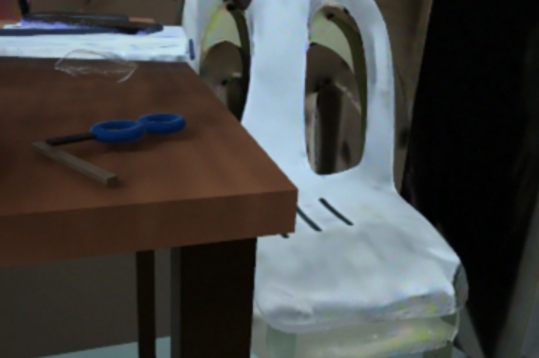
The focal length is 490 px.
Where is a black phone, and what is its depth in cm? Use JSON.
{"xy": [70, 23], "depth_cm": 58.2}
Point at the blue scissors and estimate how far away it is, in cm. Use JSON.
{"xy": [126, 133], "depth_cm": 22.9}
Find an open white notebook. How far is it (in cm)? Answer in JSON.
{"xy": [175, 48], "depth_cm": 49.2}
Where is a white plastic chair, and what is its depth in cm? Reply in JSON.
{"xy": [379, 233], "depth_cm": 71.5}
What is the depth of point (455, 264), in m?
0.74
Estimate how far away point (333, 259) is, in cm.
66.5
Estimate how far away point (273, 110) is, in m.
0.95
